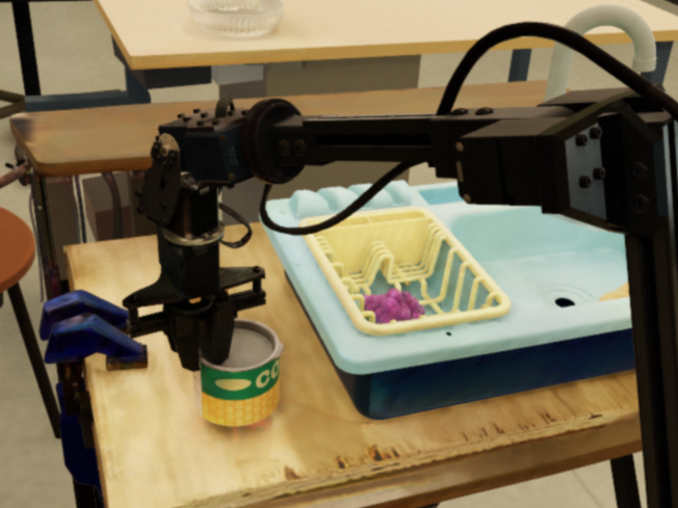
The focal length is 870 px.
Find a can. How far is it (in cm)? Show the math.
Location: (226, 404)
Edge pixels: (193, 394), (278, 391)
Size in the image = sqrt((278 - 193)^2 + (394 - 391)^2) = 85 px
Real size ≈ 6.3 cm
Depth = focal length * real size / size in the image = 870 * 6.3 / 85 = 64.5 cm
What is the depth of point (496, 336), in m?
0.658
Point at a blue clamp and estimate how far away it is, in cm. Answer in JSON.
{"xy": [76, 331], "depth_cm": 69.6}
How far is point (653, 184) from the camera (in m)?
0.351
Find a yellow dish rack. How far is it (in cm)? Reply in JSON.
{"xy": [393, 234], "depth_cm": 79.0}
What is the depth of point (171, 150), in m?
0.530
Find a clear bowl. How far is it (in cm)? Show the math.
Location: (245, 21)
Edge pixels: (190, 14), (282, 14)
Size in the image = 282 - 190 = 92 px
Real size ≈ 16.5 cm
Depth = focal length * real size / size in the image = 870 * 16.5 / 92 = 156.0 cm
